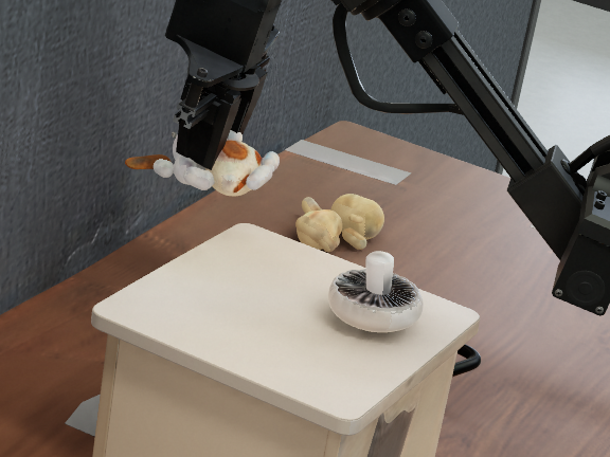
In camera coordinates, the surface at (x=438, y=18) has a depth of 895 millimetres.
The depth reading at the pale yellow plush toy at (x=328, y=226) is 1212 millimetres.
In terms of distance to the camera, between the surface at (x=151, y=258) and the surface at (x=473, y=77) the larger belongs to the surface at (x=151, y=258).
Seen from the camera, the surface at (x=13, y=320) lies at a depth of 1069 millimetres.
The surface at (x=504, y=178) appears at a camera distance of 1386 millimetres.
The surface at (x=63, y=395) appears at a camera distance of 1002 millimetres.
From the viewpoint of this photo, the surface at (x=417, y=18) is 895 millimetres away.
